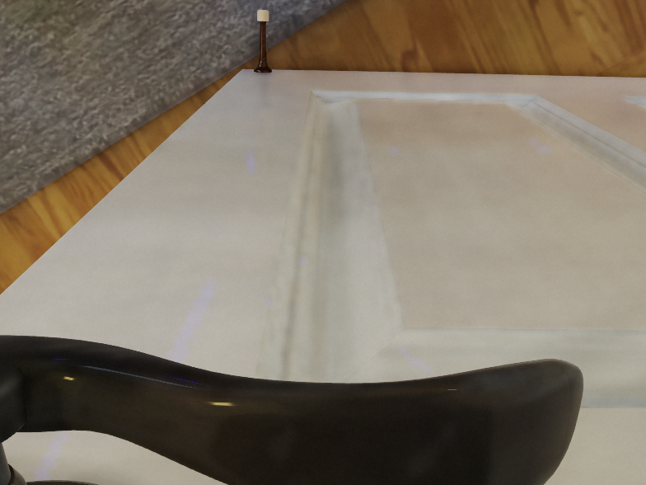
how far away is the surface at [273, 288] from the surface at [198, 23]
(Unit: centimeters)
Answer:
77.1 cm
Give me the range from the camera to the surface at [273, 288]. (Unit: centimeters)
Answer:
27.0 cm
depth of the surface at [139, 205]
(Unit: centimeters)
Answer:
36.6 cm
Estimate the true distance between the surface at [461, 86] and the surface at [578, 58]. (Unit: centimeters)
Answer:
24.6 cm
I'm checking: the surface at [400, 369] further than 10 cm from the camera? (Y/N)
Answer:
Y
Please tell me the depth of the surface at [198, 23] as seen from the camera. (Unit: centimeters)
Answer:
95.8 cm
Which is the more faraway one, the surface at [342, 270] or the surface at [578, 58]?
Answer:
the surface at [578, 58]
